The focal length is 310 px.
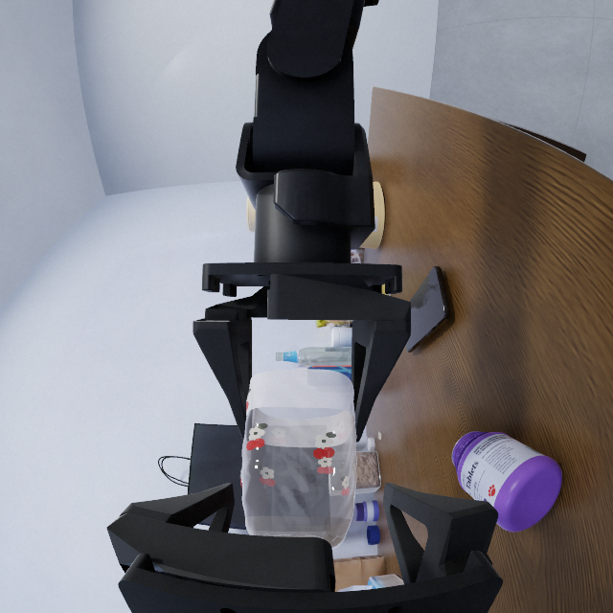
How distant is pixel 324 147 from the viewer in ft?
0.505

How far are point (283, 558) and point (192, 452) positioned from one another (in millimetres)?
685

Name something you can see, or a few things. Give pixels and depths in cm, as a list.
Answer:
- clear plastic cup [311,462]: 13.4 cm
- clear bottle [309,357]: 92.9 cm
- dark phone [431,307]: 37.8 cm

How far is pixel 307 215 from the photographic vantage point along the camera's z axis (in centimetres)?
14.3

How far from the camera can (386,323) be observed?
5.65 inches

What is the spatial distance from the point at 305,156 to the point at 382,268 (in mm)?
76

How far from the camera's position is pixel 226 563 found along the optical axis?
0.061 metres

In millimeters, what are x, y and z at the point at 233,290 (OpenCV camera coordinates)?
(-48, -10, 197)

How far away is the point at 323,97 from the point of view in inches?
5.72

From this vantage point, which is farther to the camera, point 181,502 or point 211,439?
point 211,439

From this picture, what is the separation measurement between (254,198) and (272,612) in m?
0.193

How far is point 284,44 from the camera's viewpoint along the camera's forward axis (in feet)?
0.420

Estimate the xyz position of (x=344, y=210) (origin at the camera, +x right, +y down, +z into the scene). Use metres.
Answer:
(0.019, -0.049, 0.150)

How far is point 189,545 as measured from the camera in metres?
0.066

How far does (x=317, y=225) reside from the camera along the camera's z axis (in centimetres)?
15.1

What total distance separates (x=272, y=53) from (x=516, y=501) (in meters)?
0.305

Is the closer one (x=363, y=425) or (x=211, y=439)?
(x=363, y=425)

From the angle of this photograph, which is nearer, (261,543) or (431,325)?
(261,543)
